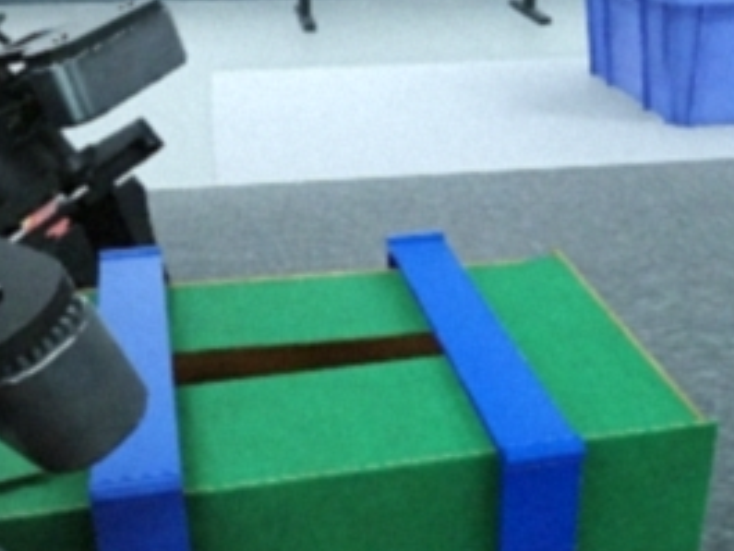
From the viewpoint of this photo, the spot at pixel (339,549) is 310 mm away.
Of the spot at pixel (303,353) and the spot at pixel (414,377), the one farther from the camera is the spot at pixel (303,353).
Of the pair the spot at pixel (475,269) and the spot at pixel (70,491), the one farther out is the spot at pixel (475,269).
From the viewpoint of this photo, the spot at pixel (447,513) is 312 mm away.
